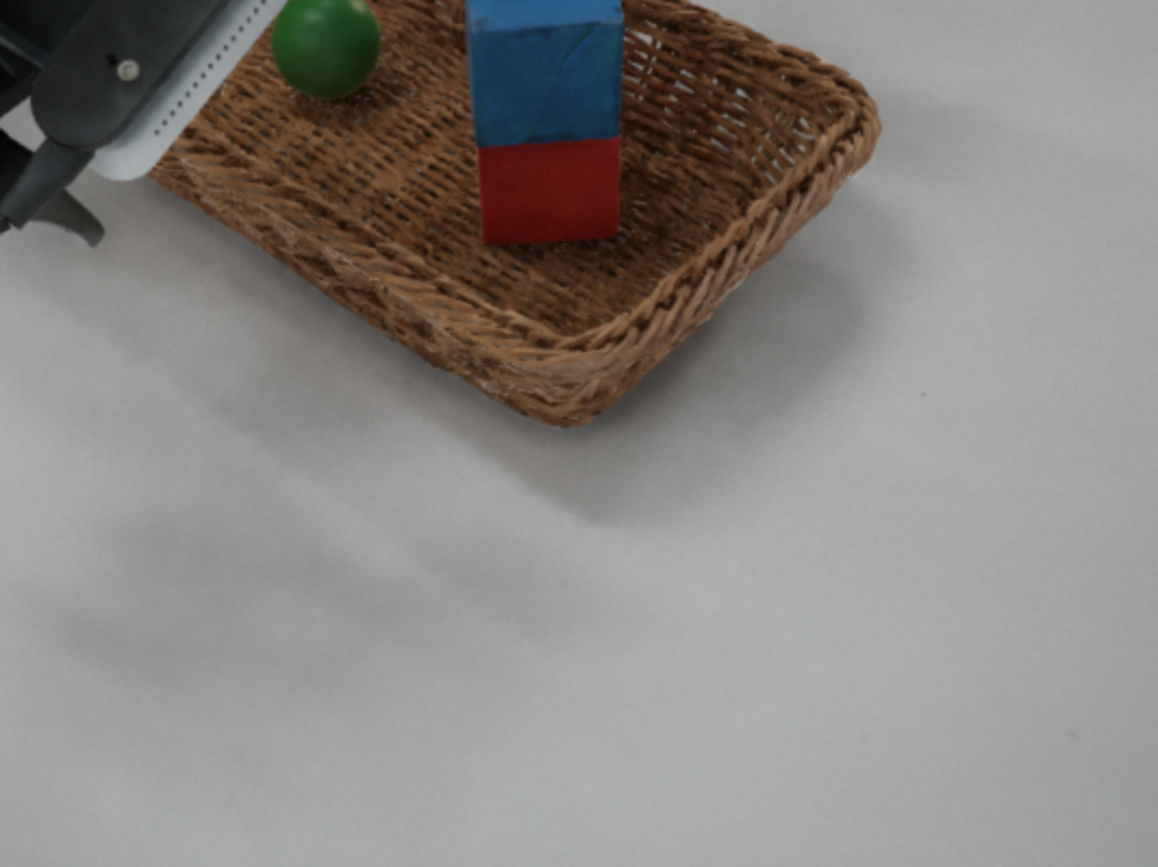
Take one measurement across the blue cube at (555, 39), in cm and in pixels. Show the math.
Physical span ≈ 5.1 cm
Opposite edges: (467, 46), (623, 35)
Span in the image = √((623 - 467)² + (46 - 35)²) = 156 px
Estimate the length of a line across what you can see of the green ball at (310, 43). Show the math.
Physical span ≈ 4.3 cm
Opposite edges: (271, 43), (382, 43)
Span in the image = 382 - 271 = 111 px
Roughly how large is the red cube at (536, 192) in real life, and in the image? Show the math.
Physical span ≈ 4.9 cm
Opposite edges: (480, 197), (618, 187)
Span in the image = √((618 - 480)² + (197 - 187)²) = 138 px
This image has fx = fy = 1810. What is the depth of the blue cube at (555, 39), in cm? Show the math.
Depth = focal length × physical span / span in the image = 1810 × 5.1 / 156 = 59.2 cm
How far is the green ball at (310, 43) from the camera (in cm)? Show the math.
Depth = focal length × physical span / span in the image = 1810 × 4.3 / 111 = 70.1 cm
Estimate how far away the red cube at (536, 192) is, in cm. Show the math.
Depth = focal length × physical span / span in the image = 1810 × 4.9 / 138 = 64.3 cm
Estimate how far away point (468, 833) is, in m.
0.530
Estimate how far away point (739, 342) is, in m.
0.656
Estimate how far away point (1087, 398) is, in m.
0.628
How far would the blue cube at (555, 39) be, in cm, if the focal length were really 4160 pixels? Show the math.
Depth = focal length × physical span / span in the image = 4160 × 5.1 / 156 = 136.0 cm
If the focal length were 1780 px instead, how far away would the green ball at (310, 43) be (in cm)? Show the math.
Depth = focal length × physical span / span in the image = 1780 × 4.3 / 111 = 69.0 cm
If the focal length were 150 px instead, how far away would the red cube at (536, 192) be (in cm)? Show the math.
Depth = focal length × physical span / span in the image = 150 × 4.9 / 138 = 5.3 cm
